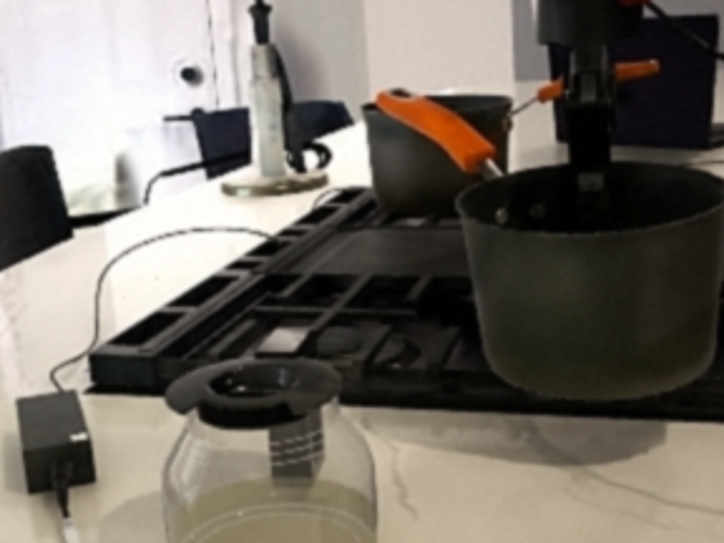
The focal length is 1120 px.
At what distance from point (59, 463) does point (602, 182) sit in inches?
16.23

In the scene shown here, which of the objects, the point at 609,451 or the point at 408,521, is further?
the point at 609,451

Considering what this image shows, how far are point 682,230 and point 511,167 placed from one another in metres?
1.237

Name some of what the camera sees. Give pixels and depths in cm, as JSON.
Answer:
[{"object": "coffee carafe", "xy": [307, 506], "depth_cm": 56.9}, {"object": "black stove cooktop", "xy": [363, 290], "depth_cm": 108.3}, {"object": "black power adapter", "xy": [56, 423], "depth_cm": 76.5}, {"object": "dark grey pot", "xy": [629, 318], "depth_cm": 67.1}]

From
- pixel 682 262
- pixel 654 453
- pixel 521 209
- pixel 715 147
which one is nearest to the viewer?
pixel 682 262

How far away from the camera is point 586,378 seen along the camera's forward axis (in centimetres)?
68.9

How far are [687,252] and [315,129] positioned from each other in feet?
7.027

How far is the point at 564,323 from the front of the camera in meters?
0.678

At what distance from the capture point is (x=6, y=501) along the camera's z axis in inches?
28.43

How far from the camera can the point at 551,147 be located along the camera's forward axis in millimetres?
2069

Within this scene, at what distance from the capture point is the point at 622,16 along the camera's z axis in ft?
2.459

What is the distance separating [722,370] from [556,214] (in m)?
0.224

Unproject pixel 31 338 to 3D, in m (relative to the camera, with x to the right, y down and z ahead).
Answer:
(-0.328, 0.066, 1.088)

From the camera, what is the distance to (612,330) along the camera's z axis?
2.210ft

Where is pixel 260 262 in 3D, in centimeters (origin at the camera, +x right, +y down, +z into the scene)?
(-11.1, -1.0, 121.5)

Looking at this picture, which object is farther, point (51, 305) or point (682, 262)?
point (51, 305)

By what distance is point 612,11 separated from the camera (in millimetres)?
746

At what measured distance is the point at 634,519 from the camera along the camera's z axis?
658 mm
